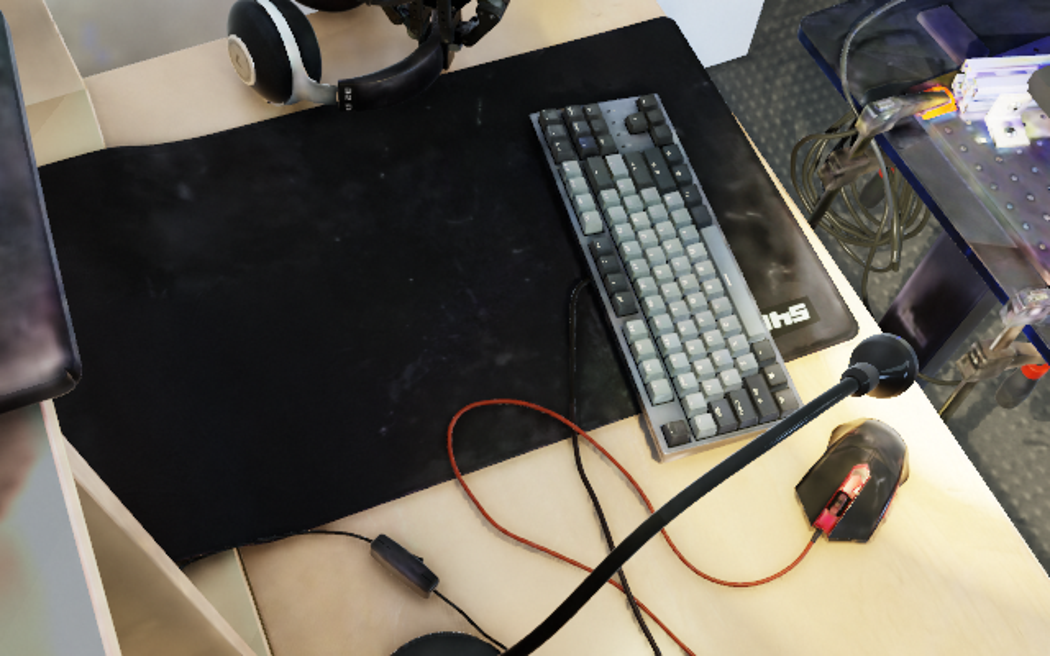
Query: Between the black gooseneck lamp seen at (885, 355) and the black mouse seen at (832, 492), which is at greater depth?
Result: The black mouse.
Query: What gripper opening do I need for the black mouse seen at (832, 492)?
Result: 66 mm.
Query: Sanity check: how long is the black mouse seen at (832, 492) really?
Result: 116 mm.
